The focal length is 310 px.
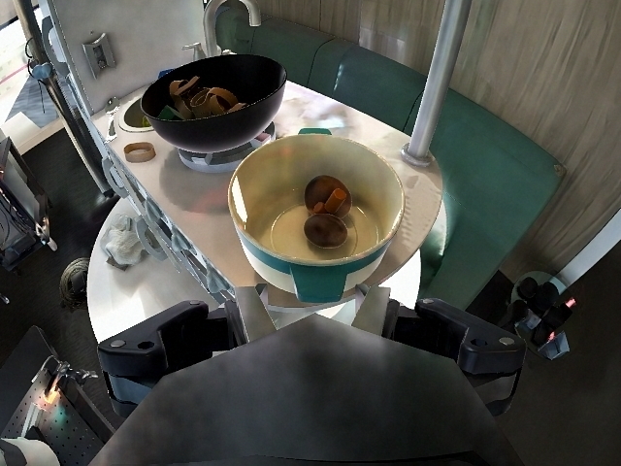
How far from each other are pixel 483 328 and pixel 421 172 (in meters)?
0.29

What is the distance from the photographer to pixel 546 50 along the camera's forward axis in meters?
0.81

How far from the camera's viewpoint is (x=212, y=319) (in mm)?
123

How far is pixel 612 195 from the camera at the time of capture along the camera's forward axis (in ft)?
2.74

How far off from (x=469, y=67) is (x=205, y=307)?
152.1 cm

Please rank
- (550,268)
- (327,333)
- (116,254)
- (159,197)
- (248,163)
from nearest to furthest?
1. (327,333)
2. (248,163)
3. (159,197)
4. (116,254)
5. (550,268)

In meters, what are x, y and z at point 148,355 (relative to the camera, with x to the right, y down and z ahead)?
(-0.048, 0.036, 0.077)

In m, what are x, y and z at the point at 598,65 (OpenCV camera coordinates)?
(1.062, -0.618, 0.653)

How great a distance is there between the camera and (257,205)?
0.27 metres

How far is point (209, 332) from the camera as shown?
0.12 m

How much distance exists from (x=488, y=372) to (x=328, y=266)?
0.11m

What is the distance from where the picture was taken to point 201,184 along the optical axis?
1.095 ft

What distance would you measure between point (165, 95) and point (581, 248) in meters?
1.67

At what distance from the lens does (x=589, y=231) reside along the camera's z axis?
3.278 feet

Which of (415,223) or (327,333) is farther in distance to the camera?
(415,223)

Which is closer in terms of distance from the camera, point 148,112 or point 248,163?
point 248,163

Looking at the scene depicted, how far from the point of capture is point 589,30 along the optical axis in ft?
1.99
